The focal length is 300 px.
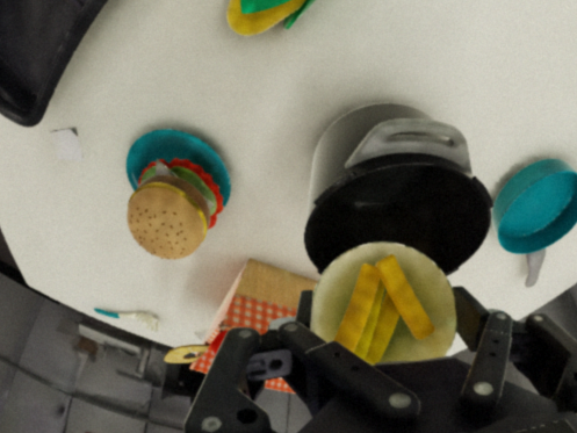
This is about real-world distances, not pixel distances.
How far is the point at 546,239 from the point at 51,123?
20.82 inches

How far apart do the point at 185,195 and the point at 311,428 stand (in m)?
0.18

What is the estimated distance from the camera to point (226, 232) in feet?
0.99

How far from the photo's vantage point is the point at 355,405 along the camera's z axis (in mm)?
72

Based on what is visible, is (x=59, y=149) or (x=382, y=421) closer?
(x=382, y=421)

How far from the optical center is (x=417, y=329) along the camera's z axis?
0.15m

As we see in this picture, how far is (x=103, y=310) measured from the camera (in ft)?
1.56

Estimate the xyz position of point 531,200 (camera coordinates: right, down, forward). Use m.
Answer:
(0.242, -0.020, 0.229)

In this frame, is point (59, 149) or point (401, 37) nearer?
point (401, 37)

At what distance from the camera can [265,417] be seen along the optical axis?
0.220ft

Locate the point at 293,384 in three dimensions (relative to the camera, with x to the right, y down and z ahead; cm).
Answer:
(0.1, 6.8, 10.8)

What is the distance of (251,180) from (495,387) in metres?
0.23

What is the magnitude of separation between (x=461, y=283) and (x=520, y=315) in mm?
219

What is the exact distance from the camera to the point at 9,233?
13.85 inches

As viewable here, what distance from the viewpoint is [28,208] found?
30.3 cm

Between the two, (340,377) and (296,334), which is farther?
(296,334)

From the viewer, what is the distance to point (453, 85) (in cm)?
17.5
